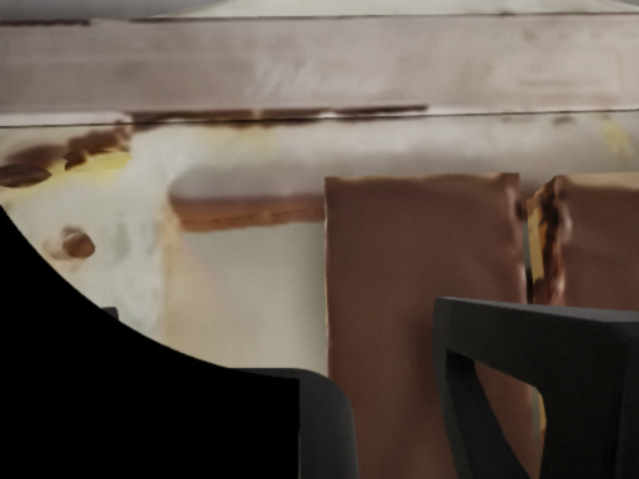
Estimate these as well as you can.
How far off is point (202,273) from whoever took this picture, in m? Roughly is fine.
I'd estimate 0.18 metres.
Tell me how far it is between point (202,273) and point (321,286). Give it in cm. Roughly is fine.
Estimated: 4 centimetres.
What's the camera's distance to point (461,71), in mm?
Around 196 millimetres.
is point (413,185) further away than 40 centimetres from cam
no
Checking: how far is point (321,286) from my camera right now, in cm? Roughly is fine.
I'd say 18 centimetres.
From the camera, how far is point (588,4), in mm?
The depth is 203 millimetres.
